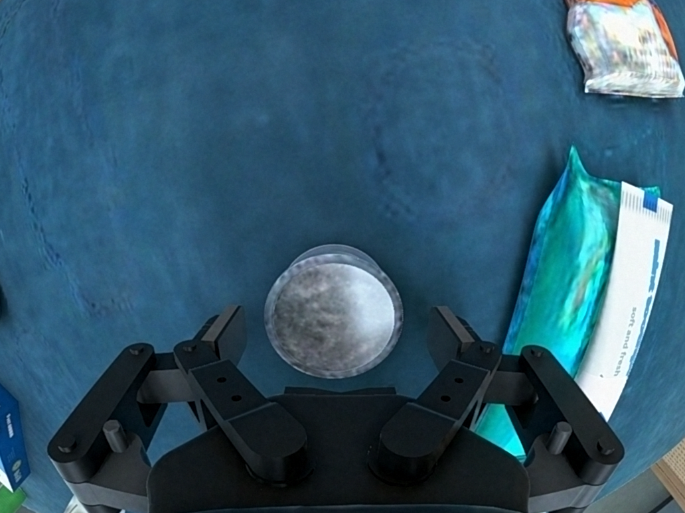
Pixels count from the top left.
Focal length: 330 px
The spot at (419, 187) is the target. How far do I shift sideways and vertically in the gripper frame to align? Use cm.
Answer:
Right by 4.0 cm / up by 6.2 cm
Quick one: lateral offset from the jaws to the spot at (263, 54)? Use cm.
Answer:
Left by 3.7 cm
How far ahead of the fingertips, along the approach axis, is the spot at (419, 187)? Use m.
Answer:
0.019 m
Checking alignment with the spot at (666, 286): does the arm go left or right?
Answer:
Right
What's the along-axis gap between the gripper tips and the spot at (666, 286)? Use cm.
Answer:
1.7 cm
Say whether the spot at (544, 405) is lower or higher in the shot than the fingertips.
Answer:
Lower
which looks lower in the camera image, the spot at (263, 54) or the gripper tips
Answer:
The gripper tips
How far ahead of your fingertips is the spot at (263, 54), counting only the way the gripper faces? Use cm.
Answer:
1.9 cm
